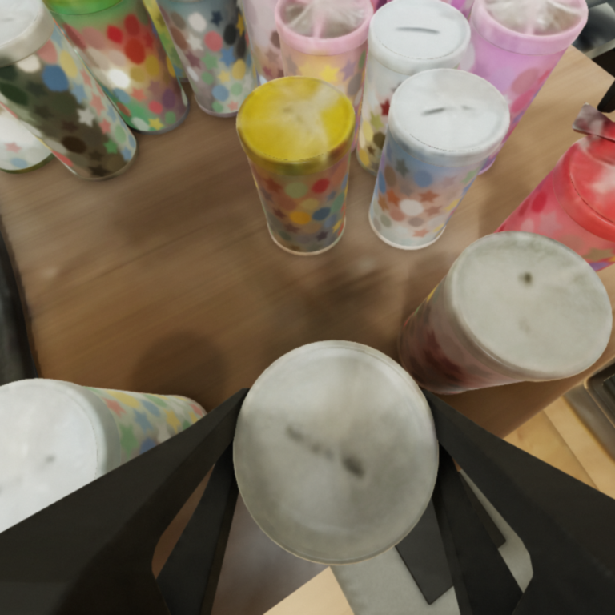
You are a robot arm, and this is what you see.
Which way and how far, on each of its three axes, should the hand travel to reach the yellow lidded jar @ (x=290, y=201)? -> Travel 1.0 inches left, 2.4 inches up and 3.8 inches forward.
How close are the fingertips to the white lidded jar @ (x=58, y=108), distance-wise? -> The gap is 10.4 inches.
